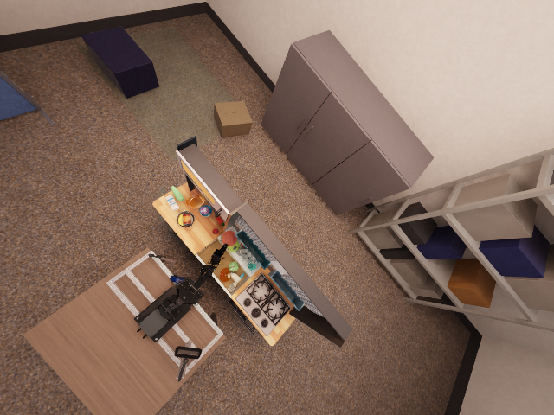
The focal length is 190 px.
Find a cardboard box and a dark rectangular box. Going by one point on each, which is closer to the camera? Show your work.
Cardboard box: at (234, 124), depth ≈ 180.9 cm
Dark rectangular box: at (129, 60), depth ≈ 156.9 cm
Comparison: 156.9 < 180.9
Closer: dark rectangular box
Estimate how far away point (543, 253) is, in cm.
120.8
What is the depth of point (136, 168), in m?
1.615
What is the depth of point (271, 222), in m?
1.881
